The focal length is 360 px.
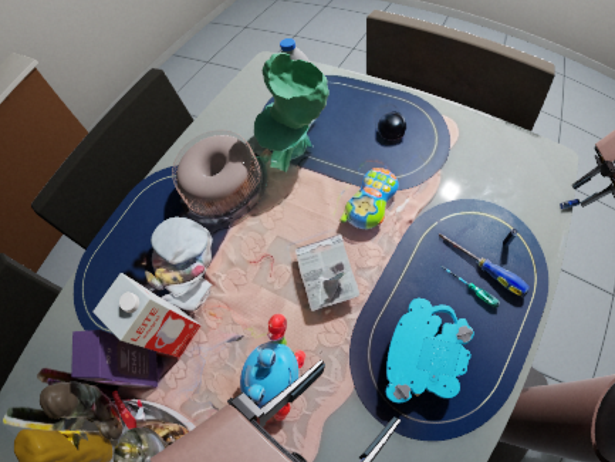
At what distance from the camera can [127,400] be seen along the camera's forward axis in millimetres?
542

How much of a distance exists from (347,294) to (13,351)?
83.5cm

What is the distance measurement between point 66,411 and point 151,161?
65.1 centimetres

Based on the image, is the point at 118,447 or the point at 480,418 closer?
the point at 118,447

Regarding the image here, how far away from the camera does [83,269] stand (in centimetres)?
70.8

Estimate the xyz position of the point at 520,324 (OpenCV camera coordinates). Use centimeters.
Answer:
(37.1, 17.0, 53.4)

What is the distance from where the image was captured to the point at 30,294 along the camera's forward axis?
2.184 ft

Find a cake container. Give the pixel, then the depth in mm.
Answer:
(223,165), 652 mm

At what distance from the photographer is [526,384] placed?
110.2 cm

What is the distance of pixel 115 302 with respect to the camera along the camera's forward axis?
0.451m

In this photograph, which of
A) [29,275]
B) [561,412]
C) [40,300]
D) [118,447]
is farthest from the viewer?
[40,300]

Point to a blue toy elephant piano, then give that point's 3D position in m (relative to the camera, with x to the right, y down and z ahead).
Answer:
(406,326), at (0.157, 0.152, 0.537)

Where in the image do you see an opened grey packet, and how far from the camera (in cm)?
[330,263], 60.8 cm

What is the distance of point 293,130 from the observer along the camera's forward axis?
645 mm

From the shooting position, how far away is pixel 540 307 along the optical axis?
53.9 cm

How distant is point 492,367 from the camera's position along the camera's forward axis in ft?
1.688

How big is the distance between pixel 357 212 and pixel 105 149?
0.593 metres

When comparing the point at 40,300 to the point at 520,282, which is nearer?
the point at 520,282

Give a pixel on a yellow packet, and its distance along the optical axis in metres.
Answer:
(49, 458), 0.362 metres

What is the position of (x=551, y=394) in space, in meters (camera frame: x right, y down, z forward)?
(0.535, 0.370, 0.603)

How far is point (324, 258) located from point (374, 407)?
268mm
